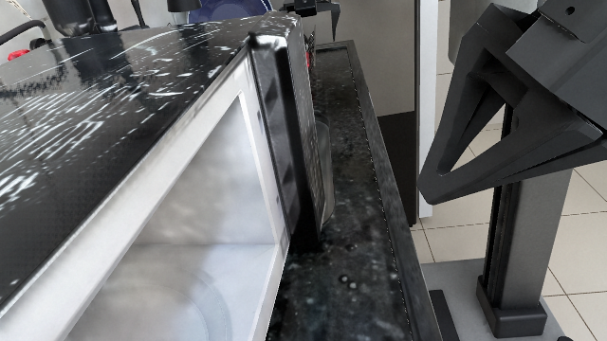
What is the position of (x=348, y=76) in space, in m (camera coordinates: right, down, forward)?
(0.114, -0.239, 1.010)

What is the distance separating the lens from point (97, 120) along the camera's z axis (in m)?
0.237

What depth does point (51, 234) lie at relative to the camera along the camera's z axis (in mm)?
149

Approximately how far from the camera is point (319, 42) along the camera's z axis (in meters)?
1.308

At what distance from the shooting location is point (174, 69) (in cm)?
30.3

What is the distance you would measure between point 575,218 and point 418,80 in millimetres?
938

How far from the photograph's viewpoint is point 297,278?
0.481 m

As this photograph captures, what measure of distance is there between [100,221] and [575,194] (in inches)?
82.48

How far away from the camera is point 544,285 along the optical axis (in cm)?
143.4

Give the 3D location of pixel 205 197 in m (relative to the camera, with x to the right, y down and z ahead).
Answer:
(-0.104, 0.029, 0.422)

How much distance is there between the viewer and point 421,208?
171.4 centimetres

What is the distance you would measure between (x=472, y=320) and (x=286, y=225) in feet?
2.940

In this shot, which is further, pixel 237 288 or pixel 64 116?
pixel 237 288

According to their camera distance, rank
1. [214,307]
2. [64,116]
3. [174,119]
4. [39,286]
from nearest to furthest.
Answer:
[39,286] → [174,119] → [64,116] → [214,307]

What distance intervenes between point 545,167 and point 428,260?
1.551 meters

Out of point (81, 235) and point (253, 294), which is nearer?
point (81, 235)

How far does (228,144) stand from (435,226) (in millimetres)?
1557

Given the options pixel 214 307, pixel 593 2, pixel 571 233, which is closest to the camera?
pixel 593 2

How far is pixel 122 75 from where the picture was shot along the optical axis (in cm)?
30.9

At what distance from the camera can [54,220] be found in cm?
15.7

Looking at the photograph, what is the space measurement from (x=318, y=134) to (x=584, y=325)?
1.126 meters

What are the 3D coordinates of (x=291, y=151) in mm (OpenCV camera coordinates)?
(-13, -21, 427)

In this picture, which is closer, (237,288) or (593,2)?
(593,2)
